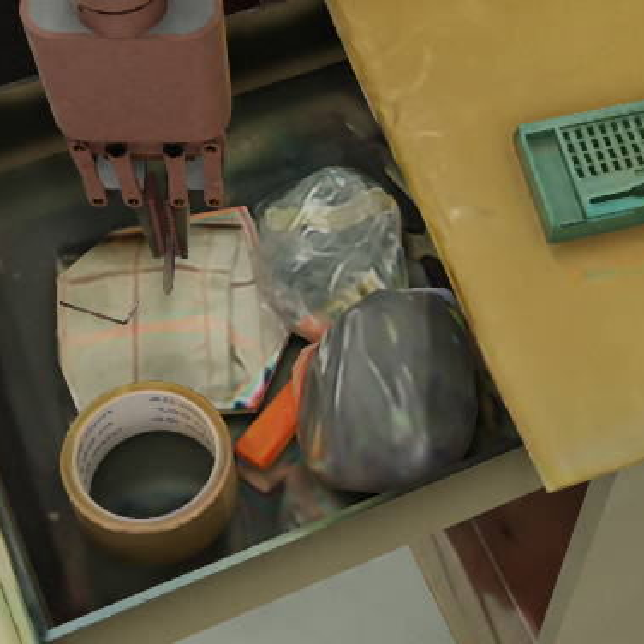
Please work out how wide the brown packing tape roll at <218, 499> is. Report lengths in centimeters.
About 9.0 cm.
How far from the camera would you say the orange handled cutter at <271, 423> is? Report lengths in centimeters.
Around 88.0 cm.
